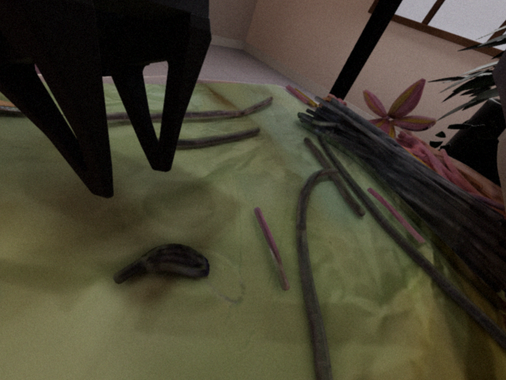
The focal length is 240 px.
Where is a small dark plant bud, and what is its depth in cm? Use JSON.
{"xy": [192, 262], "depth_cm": 14.6}
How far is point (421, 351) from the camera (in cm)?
15.6
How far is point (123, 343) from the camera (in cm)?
11.5
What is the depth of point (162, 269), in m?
0.140
